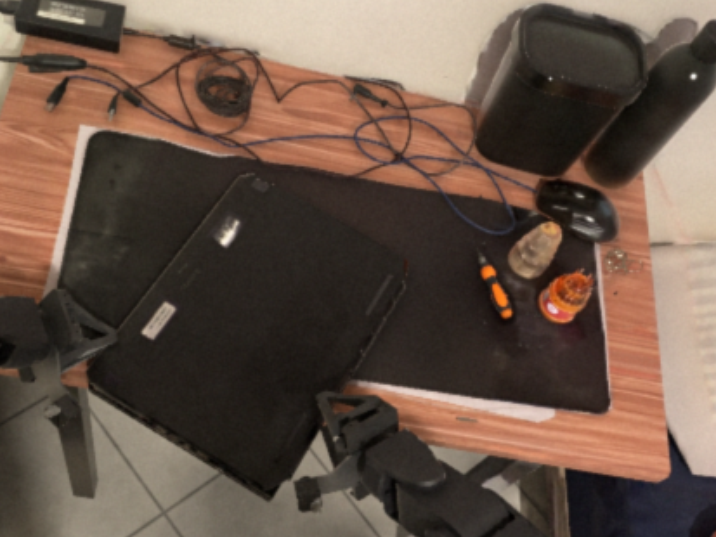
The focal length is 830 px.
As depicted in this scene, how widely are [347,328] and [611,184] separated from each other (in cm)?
49.6

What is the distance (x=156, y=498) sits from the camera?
5.528 ft

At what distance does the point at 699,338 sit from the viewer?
58.55 inches

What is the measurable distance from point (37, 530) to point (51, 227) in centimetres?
84.9

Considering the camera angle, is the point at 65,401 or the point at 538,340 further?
the point at 538,340

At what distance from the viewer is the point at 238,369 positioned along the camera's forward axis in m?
0.967

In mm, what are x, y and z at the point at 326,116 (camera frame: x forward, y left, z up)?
(1233, 49, 216)

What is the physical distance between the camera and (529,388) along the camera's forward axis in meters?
1.083

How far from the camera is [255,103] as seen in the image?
47.79 inches

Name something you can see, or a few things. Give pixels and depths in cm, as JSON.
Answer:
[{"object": "black computer mouse", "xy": [592, 210], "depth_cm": 120.9}, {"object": "black power brick", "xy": [77, 11], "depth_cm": 118.3}, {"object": "black lidded bin", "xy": [550, 80], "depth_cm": 110.3}, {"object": "black laptop back cover", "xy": [245, 394], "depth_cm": 95.4}]

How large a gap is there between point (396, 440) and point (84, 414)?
62.7 cm

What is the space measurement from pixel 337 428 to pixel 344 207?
380 millimetres

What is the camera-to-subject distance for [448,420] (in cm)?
103.4

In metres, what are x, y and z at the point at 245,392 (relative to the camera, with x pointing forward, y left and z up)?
(0.955, 0.134, -0.146)

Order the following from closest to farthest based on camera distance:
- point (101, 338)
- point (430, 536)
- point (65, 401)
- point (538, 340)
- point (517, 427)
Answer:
point (430, 536) < point (65, 401) < point (101, 338) < point (517, 427) < point (538, 340)

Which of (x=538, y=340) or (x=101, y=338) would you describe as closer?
(x=101, y=338)

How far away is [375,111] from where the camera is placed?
126.1cm

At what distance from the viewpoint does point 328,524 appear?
175.1cm
